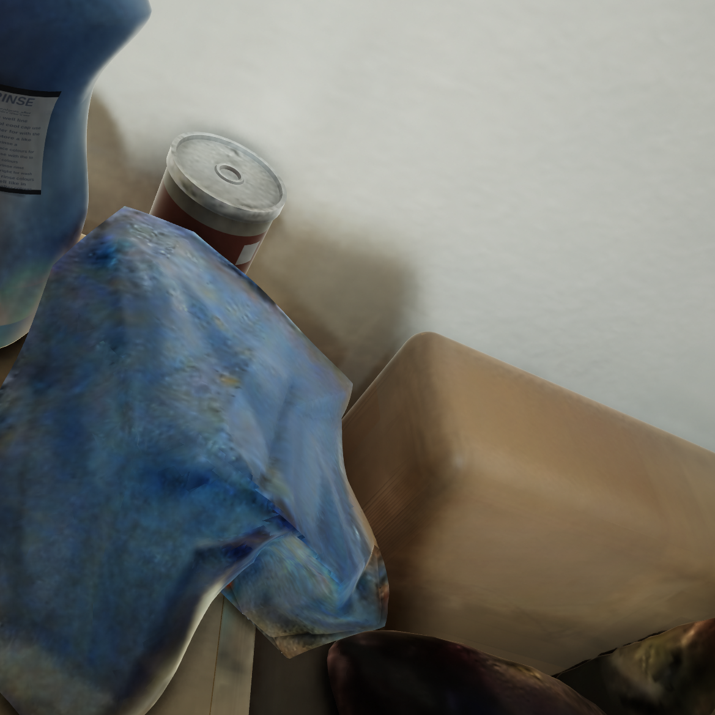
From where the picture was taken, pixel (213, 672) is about 39 centimetres away.
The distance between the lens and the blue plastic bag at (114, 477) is 33 centimetres.
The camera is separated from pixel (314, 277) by 63 centimetres.
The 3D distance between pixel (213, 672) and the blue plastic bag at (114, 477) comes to 13 centimetres.
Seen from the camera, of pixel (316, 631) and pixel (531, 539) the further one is pixel (531, 539).
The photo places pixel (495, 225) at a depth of 60 centimetres.
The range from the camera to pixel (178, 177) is 48 centimetres.
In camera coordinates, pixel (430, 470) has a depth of 51 centimetres.
